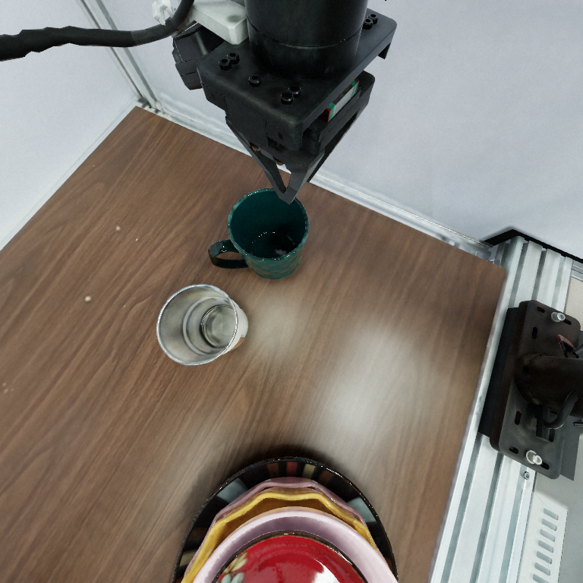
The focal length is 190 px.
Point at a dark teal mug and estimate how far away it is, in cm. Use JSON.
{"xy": [268, 242], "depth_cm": 28.4}
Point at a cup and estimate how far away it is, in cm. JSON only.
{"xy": [216, 330], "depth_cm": 24.9}
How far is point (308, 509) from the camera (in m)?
0.168
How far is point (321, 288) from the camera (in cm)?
27.8
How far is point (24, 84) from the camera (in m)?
0.260
